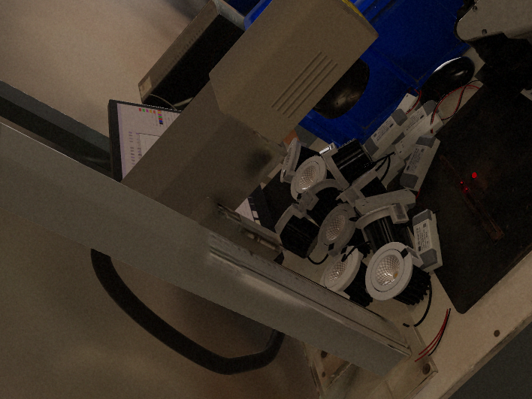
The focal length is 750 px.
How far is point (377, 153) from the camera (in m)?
1.295
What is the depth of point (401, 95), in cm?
135.5
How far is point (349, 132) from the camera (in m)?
1.386
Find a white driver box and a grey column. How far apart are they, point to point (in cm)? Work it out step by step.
White driver box: at (415, 173), depth ≈ 119.9 cm
Grey column: at (94, 204), depth ≈ 77.8 cm
Offset in the image plane ≈ 38.1 cm
Depth offset = 119.9 − 77.8 = 42.1 cm
Straight-line distance = √(offset in the image plane² + depth offset²) = √(38.1² + 42.1²) = 56.8 cm
